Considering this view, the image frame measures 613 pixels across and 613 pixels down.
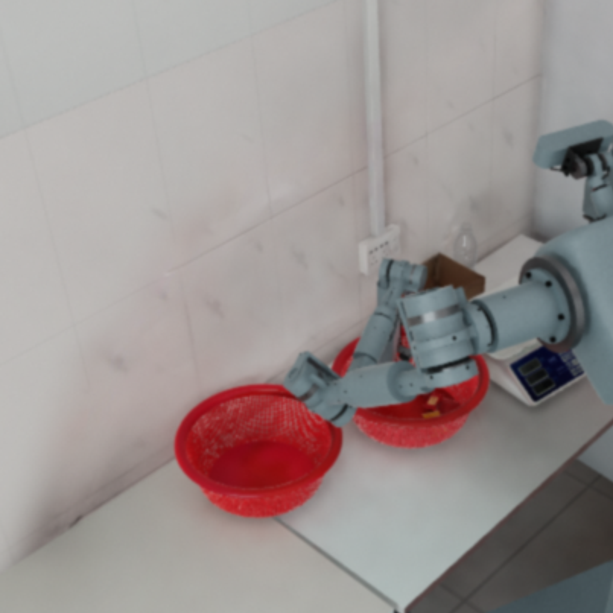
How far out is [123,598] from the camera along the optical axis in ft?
6.589

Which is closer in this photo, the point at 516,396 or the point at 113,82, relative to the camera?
the point at 113,82

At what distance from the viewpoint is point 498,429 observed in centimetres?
235.6

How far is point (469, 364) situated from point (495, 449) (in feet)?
2.229

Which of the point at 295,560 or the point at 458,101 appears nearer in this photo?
the point at 295,560

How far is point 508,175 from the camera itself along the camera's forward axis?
2.869 meters

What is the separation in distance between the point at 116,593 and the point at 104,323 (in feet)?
1.714

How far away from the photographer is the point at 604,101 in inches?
105.04

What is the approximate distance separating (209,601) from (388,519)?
40.8 cm

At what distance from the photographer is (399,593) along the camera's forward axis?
1998 mm

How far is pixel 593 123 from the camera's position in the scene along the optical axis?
1.895 m

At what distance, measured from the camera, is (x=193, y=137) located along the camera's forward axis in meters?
2.034

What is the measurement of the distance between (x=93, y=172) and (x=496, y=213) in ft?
4.407

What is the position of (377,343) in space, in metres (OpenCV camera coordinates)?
(0.142, 0.073, 2.105)

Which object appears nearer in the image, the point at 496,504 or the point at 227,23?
the point at 227,23

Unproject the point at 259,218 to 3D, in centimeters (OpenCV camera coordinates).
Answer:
(-9.9, -18.5, 224.1)

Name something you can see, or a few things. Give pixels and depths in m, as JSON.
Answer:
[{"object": "red basket", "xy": [294, 472], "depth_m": 2.264}]

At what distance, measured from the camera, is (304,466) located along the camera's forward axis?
2.278m
